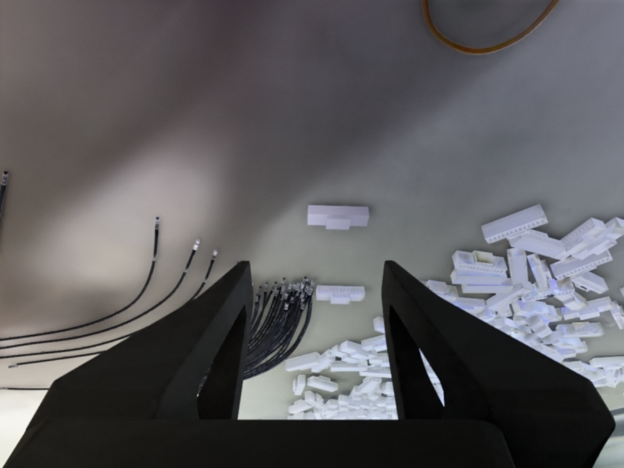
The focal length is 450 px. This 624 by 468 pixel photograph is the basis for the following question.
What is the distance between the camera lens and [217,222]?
0.712ft

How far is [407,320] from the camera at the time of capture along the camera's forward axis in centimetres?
11.2

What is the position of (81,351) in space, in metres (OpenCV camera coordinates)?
(-0.171, 0.087, 0.333)

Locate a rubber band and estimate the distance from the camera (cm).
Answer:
[556, 2], 13.4 cm

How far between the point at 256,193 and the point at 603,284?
8.10 inches

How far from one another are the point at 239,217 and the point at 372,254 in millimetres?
75

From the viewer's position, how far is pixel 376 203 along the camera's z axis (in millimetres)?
208

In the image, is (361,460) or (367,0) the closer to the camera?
(361,460)

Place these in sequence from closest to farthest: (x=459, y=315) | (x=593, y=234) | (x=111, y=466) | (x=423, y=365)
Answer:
(x=111, y=466), (x=459, y=315), (x=423, y=365), (x=593, y=234)

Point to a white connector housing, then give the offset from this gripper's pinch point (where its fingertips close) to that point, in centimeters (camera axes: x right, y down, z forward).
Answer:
(324, 216), offset (0.4, -2.2, 6.0)

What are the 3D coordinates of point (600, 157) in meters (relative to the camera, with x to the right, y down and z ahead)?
(0.121, -0.032, 0.187)

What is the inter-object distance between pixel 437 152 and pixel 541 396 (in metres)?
0.131

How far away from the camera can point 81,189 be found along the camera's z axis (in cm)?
19.8

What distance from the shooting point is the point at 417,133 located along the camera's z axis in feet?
0.576

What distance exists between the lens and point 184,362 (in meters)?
0.078

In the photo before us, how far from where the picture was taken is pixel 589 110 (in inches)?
6.63

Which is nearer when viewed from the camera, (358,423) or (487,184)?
(358,423)

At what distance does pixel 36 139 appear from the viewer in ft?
0.575

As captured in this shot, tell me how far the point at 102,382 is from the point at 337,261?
181mm
